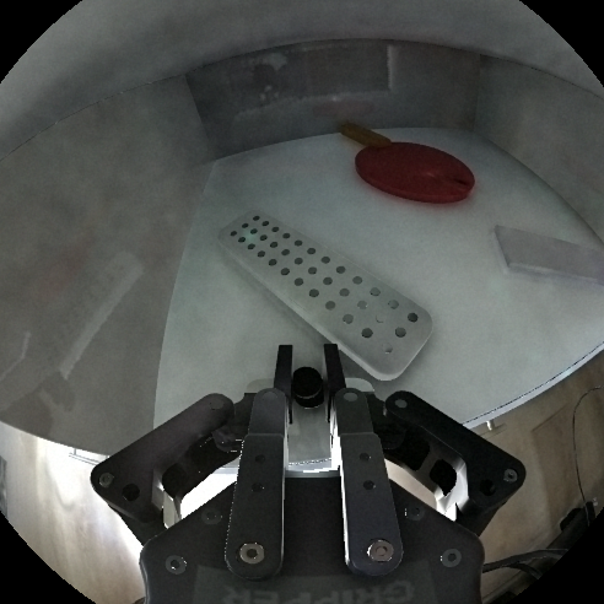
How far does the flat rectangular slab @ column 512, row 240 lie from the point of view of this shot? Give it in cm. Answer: 16.8 centimetres.
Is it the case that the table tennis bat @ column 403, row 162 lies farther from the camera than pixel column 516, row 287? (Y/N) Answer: Y
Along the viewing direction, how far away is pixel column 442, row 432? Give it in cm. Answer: I'd say 6.6 centimetres.
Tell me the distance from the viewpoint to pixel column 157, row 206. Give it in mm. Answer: Pixel column 157, row 206 sits about 194 millimetres away.
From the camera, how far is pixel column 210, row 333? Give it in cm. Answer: It's roughly 17.6 centimetres from the lens.
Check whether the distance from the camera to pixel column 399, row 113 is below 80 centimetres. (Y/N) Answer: Y
